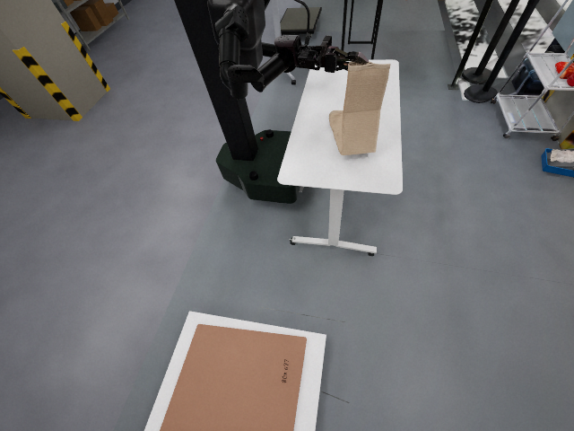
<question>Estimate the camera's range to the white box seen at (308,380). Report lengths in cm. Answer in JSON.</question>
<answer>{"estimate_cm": 145}</answer>
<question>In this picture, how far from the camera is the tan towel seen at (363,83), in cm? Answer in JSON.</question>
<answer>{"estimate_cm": 112}</answer>
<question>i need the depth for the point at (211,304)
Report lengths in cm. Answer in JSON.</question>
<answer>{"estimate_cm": 183}</answer>
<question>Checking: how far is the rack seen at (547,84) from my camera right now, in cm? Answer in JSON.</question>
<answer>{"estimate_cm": 208}</answer>
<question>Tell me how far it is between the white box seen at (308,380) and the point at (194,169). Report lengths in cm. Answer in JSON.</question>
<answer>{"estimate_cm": 202}</answer>
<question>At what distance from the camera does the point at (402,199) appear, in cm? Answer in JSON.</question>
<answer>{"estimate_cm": 217}</answer>
